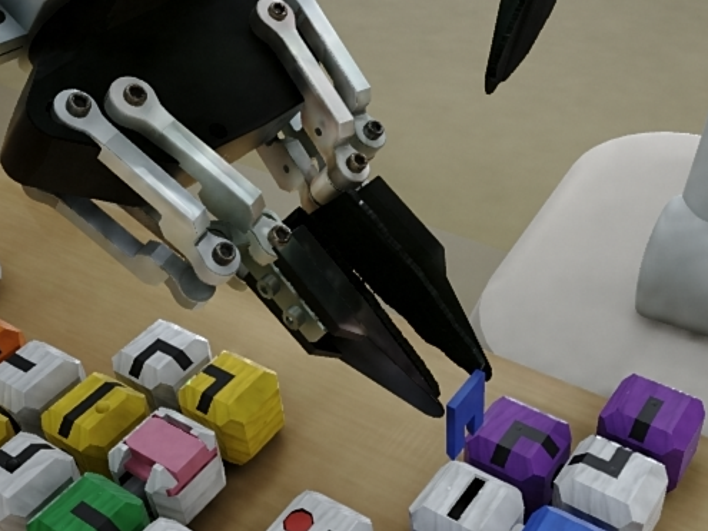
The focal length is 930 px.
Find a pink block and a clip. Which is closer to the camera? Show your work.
Pink block: at (148, 441), depth: about 29.6 cm
Clip: at (465, 410), depth: about 24.8 cm
Comparison: 24.8 < 29.6
Closer to the camera: clip
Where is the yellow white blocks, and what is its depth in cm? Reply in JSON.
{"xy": [86, 432], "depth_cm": 30.1}
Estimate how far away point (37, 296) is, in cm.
40.0
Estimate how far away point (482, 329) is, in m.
1.087
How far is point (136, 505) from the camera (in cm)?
28.0
